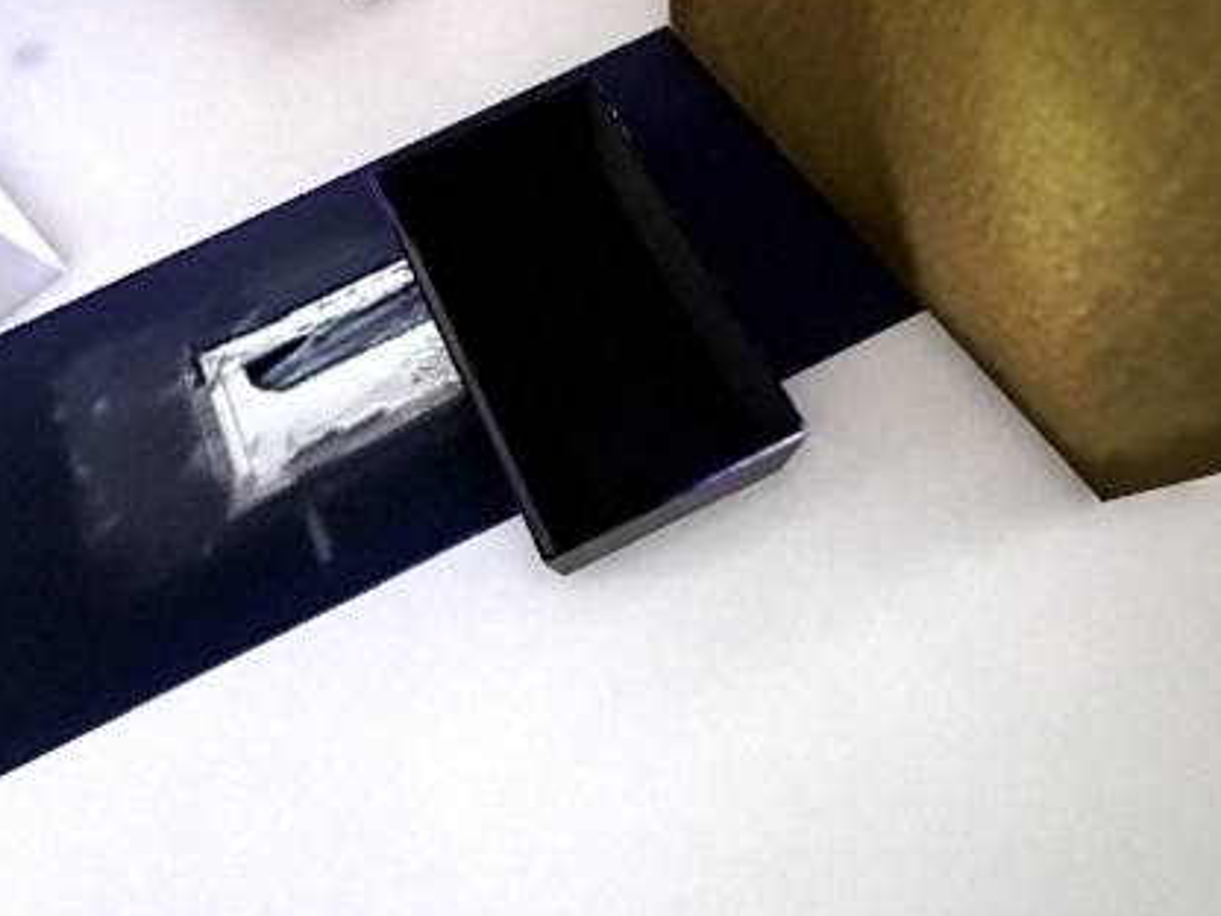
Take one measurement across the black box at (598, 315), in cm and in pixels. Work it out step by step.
True size ≈ 10.6 cm
Edges: (461, 378), (706, 267)
Apparent size = √((706 - 461)² + (378 - 267)²) = 269 px
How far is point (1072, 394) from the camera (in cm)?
22.4
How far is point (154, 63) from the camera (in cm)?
34.0
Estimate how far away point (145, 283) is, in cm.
30.2
